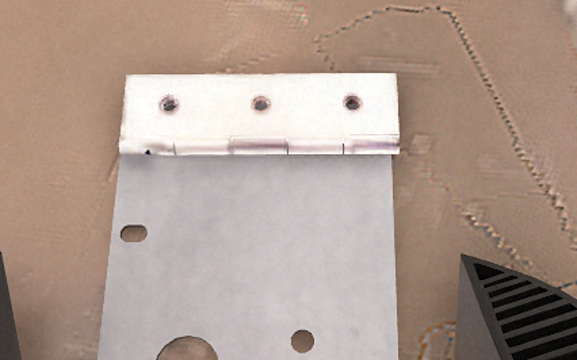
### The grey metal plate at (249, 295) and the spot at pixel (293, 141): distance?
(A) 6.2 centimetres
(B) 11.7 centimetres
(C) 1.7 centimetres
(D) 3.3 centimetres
(D)

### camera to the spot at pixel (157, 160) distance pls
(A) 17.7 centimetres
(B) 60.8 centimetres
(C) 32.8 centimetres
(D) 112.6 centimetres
(A)

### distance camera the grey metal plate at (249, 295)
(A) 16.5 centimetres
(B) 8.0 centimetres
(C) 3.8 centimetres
(A)

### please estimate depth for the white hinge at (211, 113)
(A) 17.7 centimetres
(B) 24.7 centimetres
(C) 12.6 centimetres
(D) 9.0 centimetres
(A)

